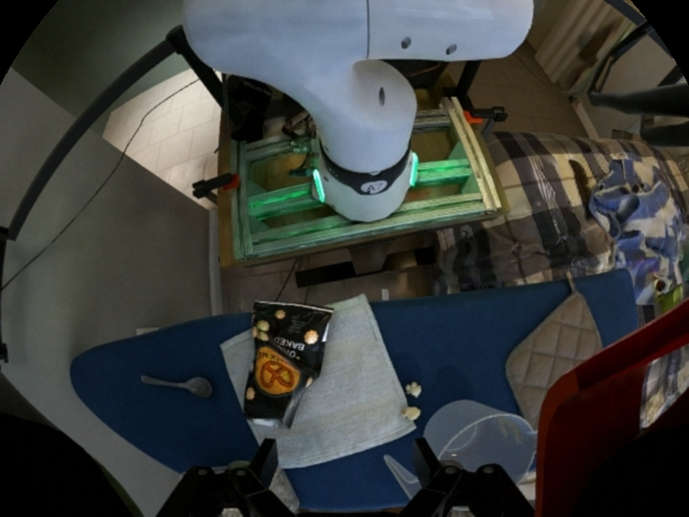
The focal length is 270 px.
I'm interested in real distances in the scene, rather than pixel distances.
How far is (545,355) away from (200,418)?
0.567 m

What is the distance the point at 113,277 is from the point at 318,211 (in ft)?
2.290

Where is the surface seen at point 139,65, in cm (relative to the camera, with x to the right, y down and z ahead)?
(-29.9, -28.2, 23.0)

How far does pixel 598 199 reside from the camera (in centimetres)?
49.6

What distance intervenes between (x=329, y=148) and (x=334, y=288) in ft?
3.382

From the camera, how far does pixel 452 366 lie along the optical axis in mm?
337

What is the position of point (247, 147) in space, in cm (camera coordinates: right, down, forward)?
(-20.1, -23.0, 49.1)

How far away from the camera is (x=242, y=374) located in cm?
34.9

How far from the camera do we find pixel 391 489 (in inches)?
11.71

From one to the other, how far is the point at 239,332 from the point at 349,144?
11.92 inches

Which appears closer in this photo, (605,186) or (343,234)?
(343,234)

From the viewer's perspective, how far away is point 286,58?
132 millimetres

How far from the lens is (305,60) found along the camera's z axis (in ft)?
0.446

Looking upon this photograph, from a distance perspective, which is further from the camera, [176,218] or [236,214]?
[176,218]

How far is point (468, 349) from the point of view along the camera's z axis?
0.341 meters

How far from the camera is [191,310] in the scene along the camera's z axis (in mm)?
1023
